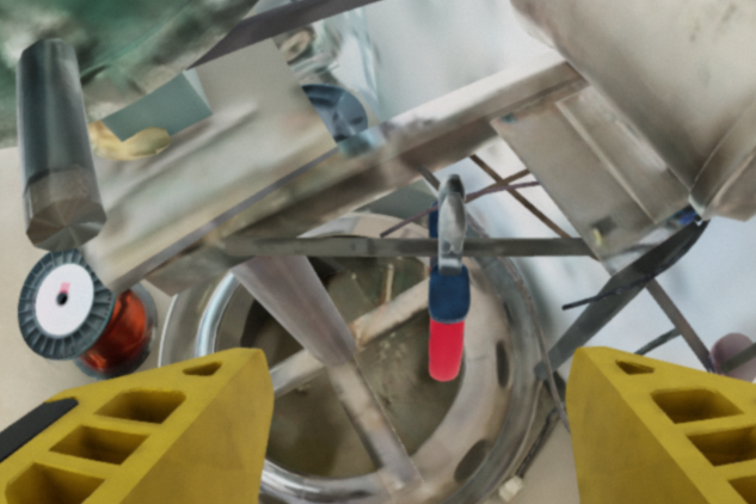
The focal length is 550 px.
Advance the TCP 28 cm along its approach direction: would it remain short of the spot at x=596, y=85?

no

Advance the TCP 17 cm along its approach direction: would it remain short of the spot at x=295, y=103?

yes

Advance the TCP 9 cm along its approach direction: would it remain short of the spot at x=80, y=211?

no

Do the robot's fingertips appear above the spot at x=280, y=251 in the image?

no

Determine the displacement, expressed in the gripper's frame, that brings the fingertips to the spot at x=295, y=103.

left by 6.9 cm / down by 2.0 cm / forward by 22.1 cm

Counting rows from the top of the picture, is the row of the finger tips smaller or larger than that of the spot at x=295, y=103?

larger

